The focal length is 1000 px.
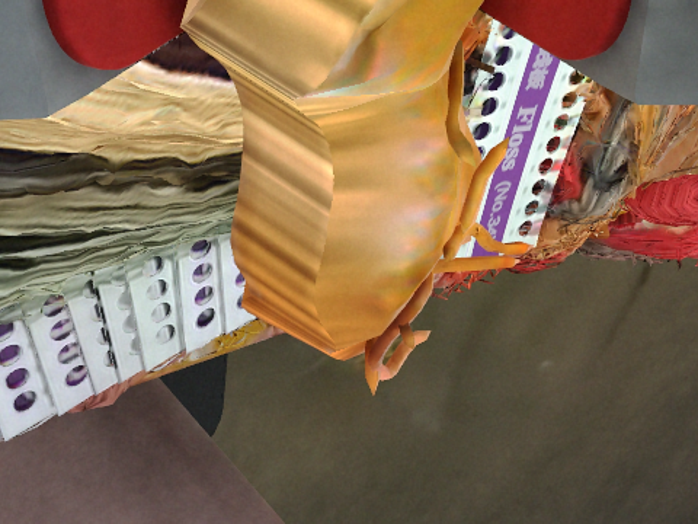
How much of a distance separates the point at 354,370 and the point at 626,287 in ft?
2.23

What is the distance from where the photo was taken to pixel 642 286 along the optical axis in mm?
1998

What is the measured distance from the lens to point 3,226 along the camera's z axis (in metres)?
0.35

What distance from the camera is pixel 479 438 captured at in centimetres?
189.4

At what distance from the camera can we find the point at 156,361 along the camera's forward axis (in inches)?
18.19

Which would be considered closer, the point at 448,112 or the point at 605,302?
the point at 448,112

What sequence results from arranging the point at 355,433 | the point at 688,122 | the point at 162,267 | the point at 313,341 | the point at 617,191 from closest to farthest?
the point at 313,341 → the point at 162,267 → the point at 617,191 → the point at 688,122 → the point at 355,433

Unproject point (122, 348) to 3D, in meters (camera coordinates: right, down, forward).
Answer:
(-0.100, 0.038, 0.445)

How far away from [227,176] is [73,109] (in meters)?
0.08

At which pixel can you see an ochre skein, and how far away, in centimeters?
(322,162), 12.8 centimeters

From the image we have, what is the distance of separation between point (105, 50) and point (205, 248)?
349mm

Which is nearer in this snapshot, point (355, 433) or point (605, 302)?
point (355, 433)

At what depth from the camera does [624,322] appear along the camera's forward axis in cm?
202.5

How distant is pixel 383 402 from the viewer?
1.66 metres

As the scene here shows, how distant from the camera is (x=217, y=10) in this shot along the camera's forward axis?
0.10 metres

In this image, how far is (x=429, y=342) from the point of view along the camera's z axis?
165.5cm

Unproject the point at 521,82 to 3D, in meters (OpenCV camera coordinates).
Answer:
(0.085, -0.089, 0.490)
